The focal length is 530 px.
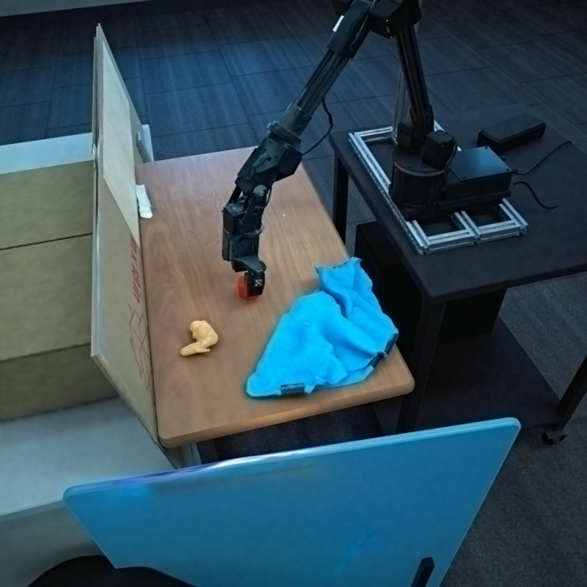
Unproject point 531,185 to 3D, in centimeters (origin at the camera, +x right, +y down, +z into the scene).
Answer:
(45.3, -20.6, 101.5)

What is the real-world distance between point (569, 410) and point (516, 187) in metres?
0.584

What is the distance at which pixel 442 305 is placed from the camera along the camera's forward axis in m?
0.857

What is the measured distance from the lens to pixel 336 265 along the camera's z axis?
2.874 feet

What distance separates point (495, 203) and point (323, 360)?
0.455 metres

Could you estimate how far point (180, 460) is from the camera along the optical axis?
0.747 meters

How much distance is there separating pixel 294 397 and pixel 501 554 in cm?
83.0

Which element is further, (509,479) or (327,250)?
(509,479)

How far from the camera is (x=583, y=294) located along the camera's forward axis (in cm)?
177.2

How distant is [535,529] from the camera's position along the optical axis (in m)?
1.244

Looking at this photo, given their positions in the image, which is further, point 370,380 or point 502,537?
point 502,537

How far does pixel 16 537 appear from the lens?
2.570 feet

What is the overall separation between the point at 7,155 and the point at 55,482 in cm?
97.5

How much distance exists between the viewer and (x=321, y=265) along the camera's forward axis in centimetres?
87.6

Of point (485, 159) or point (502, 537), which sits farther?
point (502, 537)

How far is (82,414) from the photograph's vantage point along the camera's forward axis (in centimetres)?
81.8

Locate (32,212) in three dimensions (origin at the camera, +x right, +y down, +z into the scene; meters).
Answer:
(-0.471, -0.147, 0.963)

